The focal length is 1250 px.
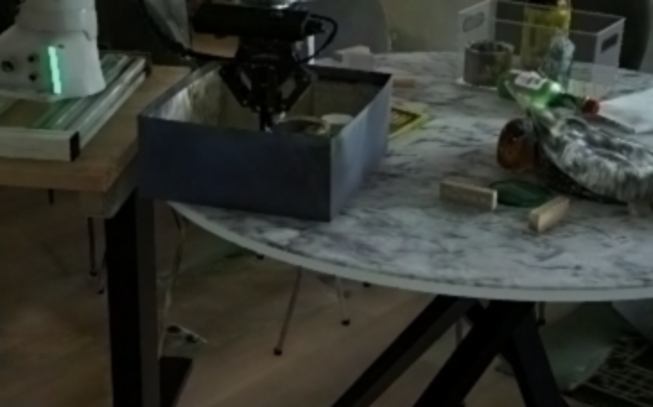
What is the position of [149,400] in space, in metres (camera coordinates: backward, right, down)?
(-2.282, -0.324, 0.361)

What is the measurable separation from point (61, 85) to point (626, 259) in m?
0.968

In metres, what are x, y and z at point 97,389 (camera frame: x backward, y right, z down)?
(-2.653, -0.487, 0.397)

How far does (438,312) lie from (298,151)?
0.505m

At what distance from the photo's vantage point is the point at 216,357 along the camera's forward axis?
280.0cm

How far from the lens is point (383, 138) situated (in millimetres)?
1820

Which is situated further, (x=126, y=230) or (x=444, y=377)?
(x=126, y=230)

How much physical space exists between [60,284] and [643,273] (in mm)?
1960

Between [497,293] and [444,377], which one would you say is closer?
[497,293]

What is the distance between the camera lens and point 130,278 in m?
2.136

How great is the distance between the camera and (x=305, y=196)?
159.1cm

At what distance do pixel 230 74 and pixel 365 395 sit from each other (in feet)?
2.754

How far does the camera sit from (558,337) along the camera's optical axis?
292.0cm

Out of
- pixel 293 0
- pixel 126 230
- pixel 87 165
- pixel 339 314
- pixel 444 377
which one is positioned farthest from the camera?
pixel 339 314

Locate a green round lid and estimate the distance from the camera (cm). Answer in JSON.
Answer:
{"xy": [526, 198], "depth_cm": 168.1}

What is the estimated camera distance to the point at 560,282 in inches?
57.05

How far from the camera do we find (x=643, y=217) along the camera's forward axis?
1.637m

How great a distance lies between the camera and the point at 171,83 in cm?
227.0
